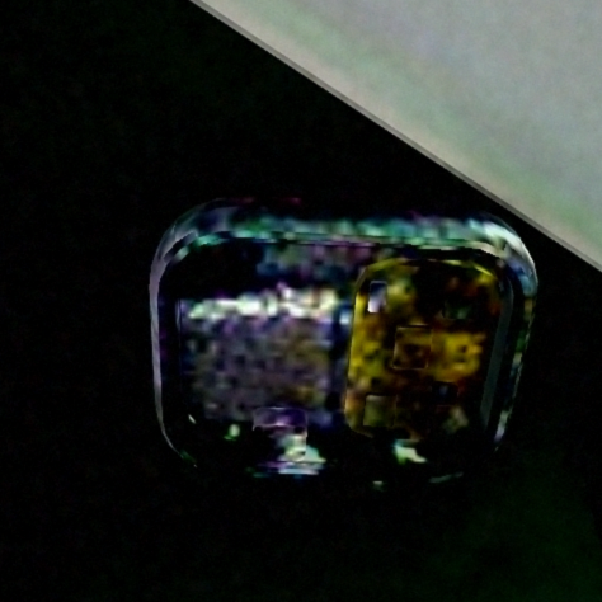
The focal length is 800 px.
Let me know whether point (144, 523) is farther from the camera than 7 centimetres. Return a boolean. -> true
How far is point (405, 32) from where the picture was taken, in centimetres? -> about 8.3 centimetres
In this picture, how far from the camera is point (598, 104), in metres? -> about 0.087 metres
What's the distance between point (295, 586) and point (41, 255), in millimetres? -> about 70 millimetres
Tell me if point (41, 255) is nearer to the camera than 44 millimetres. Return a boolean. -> false
